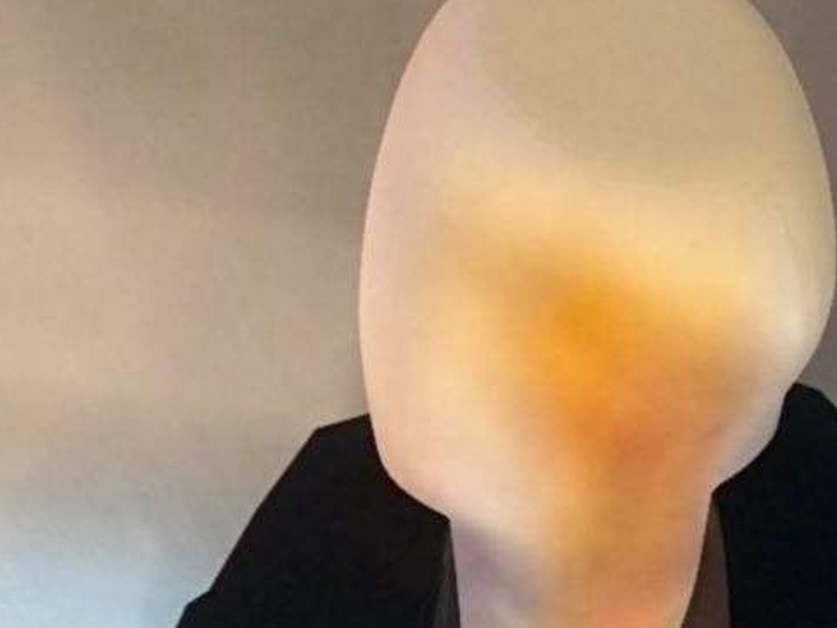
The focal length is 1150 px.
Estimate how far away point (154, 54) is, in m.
0.150
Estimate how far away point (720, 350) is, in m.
0.070
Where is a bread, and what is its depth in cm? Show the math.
Position in the image: (571, 405)
Edges: (361, 351), (814, 351)
Apparent size = 814 - 361 = 453 px
Actual size ≈ 3.1 cm
Depth = focal length × actual size / apparent size = 1150 × 3.1 / 453 = 7.9 cm
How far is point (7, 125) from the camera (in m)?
0.157
